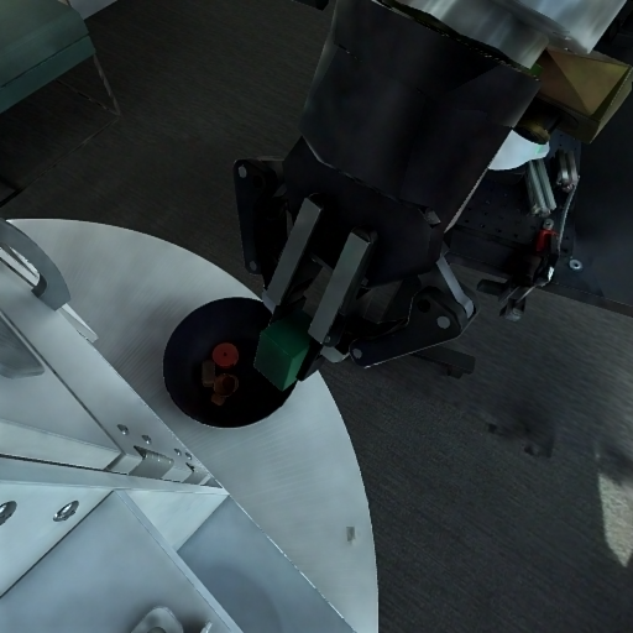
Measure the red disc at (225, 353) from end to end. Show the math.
True size ~ 3.6 cm
Edges: (225, 342), (225, 368)
Size in the image = 368 - 342 = 26 px
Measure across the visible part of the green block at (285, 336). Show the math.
True size ~ 4.5 cm
Edges: (268, 379), (298, 307)
Size in the image = sqrt((298 - 268)**2 + (379 - 307)**2) = 78 px
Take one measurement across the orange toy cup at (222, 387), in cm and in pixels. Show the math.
True size ~ 4.3 cm
Edges: (210, 399), (234, 376)
Size in the image = sqrt((234 - 210)**2 + (399 - 376)**2) = 33 px
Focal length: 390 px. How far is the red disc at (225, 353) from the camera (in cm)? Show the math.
Depth = focal length * true size / size in the image = 390 * 3.6 / 26 = 54.0 cm
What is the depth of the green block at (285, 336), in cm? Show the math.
Depth = focal length * true size / size in the image = 390 * 4.5 / 78 = 22.5 cm
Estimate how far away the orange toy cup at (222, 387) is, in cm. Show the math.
Depth = focal length * true size / size in the image = 390 * 4.3 / 33 = 50.8 cm
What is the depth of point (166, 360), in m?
0.480
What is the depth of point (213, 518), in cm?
39.8
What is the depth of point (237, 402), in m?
0.521
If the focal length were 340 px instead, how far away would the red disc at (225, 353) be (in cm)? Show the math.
Depth = focal length * true size / size in the image = 340 * 3.6 / 26 = 47.1 cm
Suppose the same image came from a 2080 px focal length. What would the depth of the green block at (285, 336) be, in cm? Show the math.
Depth = focal length * true size / size in the image = 2080 * 4.5 / 78 = 120.0 cm
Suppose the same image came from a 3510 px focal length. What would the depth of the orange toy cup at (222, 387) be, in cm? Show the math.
Depth = focal length * true size / size in the image = 3510 * 4.3 / 33 = 457.4 cm
